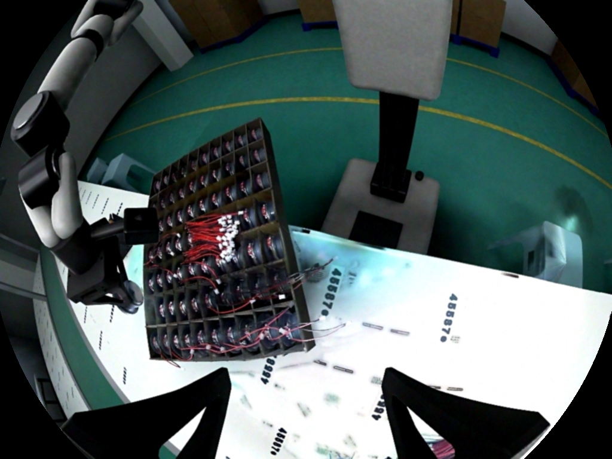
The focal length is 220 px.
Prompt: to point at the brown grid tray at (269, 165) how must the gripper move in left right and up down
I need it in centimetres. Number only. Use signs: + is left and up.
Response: (6.5, 15.5)

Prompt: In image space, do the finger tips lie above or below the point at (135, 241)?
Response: below

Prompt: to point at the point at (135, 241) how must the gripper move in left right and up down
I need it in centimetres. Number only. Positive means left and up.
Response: (18.1, 5.0)

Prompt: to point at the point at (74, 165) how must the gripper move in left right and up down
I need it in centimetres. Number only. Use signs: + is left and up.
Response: (22.8, 13.2)

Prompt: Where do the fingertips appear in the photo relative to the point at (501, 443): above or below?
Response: above

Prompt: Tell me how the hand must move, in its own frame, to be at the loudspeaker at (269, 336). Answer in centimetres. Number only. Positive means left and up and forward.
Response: (5.0, -9.4, 17.9)

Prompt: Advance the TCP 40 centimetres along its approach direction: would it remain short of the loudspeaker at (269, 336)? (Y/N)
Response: N

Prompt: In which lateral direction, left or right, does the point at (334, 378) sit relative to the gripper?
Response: right

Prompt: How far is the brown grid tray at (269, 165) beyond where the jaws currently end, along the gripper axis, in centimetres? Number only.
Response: 29.9

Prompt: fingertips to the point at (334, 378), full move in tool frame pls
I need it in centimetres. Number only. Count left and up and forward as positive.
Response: (-4.3, -17.0, 17.2)

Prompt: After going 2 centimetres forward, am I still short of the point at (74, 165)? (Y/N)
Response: Y

